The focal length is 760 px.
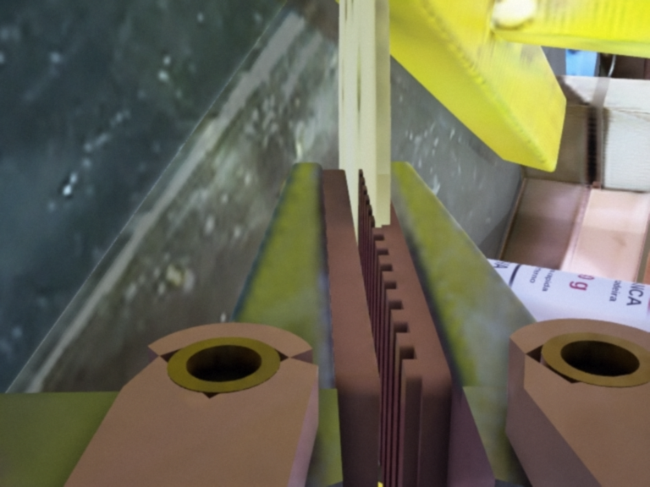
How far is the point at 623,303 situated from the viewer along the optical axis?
1.502 ft

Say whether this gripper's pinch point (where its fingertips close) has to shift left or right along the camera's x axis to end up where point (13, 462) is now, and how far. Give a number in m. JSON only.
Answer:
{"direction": "left", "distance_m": 0.020}

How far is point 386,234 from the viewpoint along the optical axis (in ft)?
0.253

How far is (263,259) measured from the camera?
0.068 metres

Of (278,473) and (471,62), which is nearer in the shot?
(278,473)

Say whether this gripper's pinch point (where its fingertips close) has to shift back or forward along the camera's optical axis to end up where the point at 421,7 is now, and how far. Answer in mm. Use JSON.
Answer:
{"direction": "forward", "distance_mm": 133}

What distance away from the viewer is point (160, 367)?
0.131ft

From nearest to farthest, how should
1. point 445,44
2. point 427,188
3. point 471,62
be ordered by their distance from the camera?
point 427,188 → point 445,44 → point 471,62

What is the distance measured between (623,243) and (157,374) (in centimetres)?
56.6

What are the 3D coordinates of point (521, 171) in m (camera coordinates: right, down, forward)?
(0.161, -0.059, 0.622)

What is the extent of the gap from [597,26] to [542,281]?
22.9cm

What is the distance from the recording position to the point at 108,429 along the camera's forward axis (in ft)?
0.114

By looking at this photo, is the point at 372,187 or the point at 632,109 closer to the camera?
the point at 372,187

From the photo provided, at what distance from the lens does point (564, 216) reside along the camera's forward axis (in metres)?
0.591

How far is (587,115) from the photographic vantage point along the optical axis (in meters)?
0.544

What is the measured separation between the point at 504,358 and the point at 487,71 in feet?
0.936

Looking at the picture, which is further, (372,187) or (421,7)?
(421,7)

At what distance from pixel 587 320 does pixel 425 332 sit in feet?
0.047

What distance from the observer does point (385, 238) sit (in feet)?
0.249

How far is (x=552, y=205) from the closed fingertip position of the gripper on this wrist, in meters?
0.527

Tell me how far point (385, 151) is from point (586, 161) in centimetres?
54.3

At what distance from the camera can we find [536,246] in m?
0.583

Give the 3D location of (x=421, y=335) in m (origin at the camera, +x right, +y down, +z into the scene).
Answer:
(0.007, 0.007, 0.056)

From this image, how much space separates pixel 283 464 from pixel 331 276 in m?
0.036

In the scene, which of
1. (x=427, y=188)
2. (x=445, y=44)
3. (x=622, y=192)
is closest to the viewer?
(x=427, y=188)

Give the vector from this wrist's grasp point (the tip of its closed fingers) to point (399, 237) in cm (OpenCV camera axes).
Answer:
(0.4, 0.0, -2.8)

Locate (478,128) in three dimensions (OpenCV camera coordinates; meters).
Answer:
(0.088, -0.066, 0.435)
